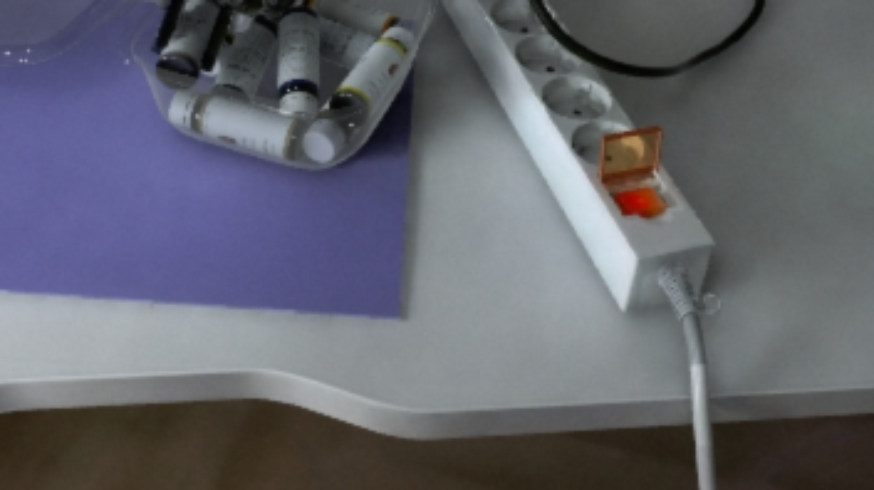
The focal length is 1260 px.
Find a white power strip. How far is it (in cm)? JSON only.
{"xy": [630, 241], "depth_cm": 63.0}
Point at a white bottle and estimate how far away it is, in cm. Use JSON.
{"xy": [290, 45], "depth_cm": 73.8}
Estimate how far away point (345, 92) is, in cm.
68.7
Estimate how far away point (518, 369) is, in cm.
61.1
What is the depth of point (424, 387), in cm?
59.7
